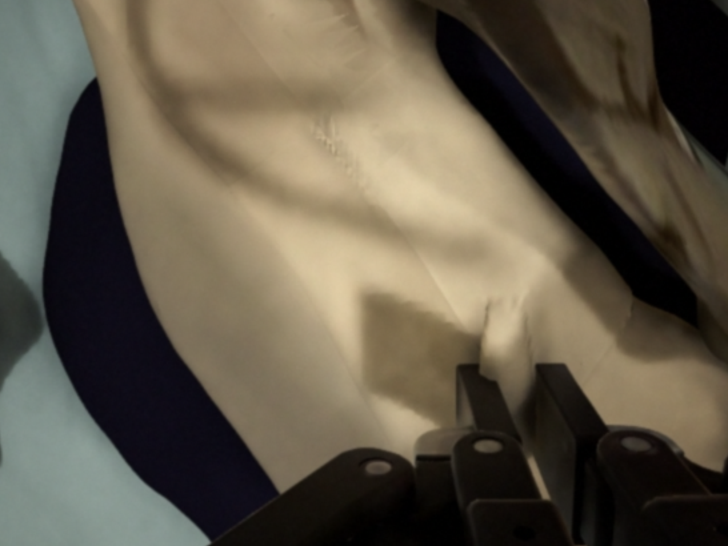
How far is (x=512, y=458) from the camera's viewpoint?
0.116 meters

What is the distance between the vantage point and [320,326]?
200 mm

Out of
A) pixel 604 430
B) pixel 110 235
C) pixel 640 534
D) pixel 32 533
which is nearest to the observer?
pixel 640 534

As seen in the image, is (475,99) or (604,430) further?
(475,99)

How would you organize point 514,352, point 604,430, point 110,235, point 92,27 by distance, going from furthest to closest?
1. point 110,235
2. point 92,27
3. point 514,352
4. point 604,430

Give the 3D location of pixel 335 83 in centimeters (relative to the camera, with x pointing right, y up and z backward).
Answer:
(-0.6, 4.2, -16.6)

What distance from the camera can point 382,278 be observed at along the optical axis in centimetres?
18.2

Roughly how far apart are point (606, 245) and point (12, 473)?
25.2 cm

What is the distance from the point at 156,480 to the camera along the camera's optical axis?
0.259 metres

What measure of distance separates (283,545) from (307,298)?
0.351 feet

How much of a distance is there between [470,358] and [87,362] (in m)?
0.155

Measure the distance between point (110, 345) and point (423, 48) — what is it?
0.156m

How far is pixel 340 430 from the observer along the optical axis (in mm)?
198

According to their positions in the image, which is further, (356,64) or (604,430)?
(356,64)

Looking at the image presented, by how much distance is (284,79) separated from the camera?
0.170m

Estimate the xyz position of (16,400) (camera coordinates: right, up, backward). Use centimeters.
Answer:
(-13.7, -5.0, -29.6)

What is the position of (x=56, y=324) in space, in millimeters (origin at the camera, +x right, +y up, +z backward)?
(-113, -19, -278)

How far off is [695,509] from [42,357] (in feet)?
0.854

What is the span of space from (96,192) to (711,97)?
209 millimetres

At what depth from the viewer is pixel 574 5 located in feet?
0.443

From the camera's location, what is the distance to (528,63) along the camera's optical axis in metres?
0.127

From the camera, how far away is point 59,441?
30.4 centimetres
